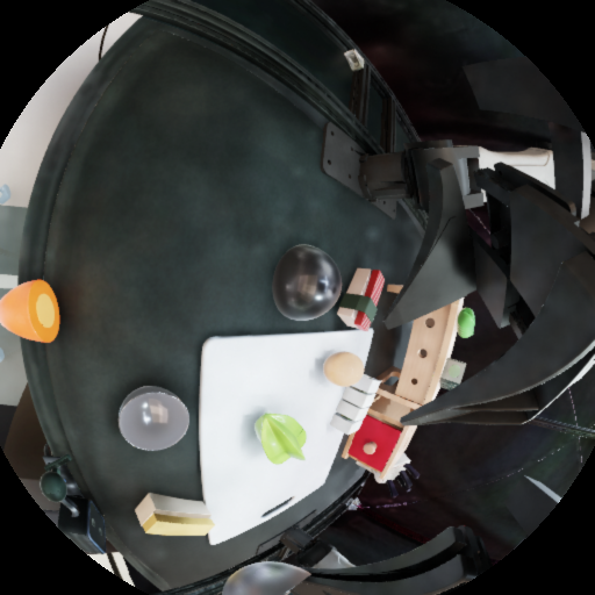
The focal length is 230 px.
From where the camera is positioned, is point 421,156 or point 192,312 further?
point 421,156

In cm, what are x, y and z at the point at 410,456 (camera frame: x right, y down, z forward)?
(37.0, 51.7, 55.7)

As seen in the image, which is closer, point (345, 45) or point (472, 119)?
point (345, 45)

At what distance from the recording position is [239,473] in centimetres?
20.0

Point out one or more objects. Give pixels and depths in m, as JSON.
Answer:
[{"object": "orange carrot", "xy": [43, 300], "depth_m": 0.066}, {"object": "shiny dark bowl", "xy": [314, 292], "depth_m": 0.187}, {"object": "small gray bowl", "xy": [152, 421], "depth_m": 0.131}, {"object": "light green toy vegetable", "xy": [282, 435], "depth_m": 0.179}, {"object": "white block", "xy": [359, 401], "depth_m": 0.297}, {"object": "yellow block", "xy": [187, 529], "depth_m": 0.124}]

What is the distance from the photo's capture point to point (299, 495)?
31.3 centimetres

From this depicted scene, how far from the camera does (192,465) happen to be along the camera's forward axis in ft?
0.537

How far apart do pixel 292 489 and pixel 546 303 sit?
16.36 inches

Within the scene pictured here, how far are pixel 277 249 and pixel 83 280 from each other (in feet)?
0.500

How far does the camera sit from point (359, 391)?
1.015ft

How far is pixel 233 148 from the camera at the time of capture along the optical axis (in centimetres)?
14.4

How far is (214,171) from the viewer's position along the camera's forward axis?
0.458ft

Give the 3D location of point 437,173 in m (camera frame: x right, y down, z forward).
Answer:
(0.074, -0.065, 0.093)

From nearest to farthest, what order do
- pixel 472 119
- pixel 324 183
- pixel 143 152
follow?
1. pixel 143 152
2. pixel 324 183
3. pixel 472 119

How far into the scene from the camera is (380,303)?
367 millimetres

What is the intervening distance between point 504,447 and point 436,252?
0.720m

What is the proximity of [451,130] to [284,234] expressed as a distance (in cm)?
47.0

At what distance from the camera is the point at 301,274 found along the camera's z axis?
0.607 ft
